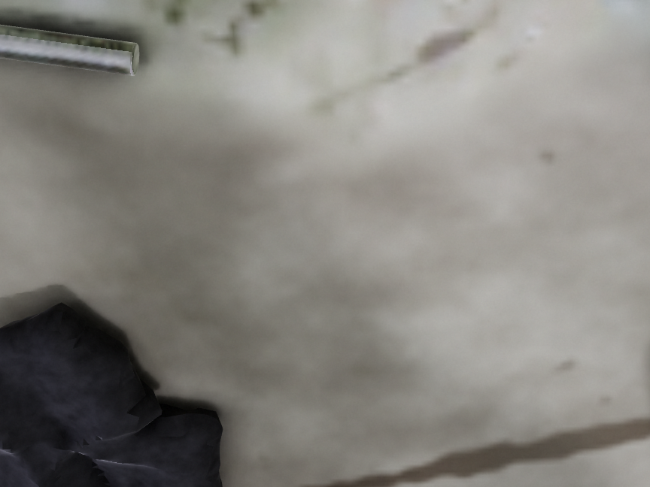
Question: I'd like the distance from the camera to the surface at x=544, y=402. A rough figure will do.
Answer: Approximately 11 in.

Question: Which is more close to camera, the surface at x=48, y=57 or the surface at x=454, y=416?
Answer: The surface at x=48, y=57 is closer to the camera.

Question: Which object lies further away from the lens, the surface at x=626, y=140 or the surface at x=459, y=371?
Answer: The surface at x=459, y=371 is farther.

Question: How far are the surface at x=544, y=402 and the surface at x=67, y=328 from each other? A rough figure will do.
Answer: It's about 6 in.

